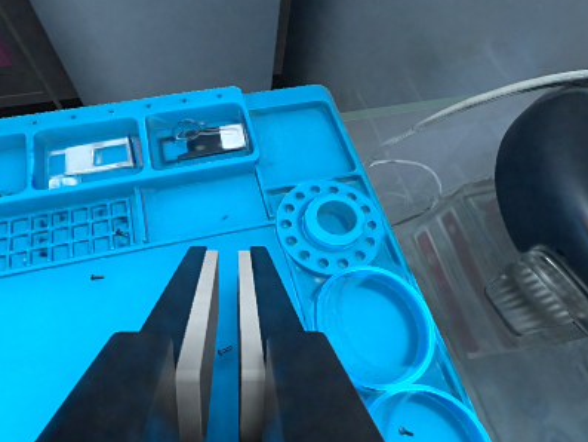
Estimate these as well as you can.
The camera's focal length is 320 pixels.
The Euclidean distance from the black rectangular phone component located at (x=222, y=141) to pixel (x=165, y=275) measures 6.2 cm.
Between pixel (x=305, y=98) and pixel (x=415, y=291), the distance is 9.5 cm.
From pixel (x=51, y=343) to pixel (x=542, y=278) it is 16.7 cm.
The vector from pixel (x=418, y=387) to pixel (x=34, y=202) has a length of 14.4 cm.
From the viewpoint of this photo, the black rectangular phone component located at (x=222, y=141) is 13.8 cm away.
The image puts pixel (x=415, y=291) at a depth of 11.3 cm.
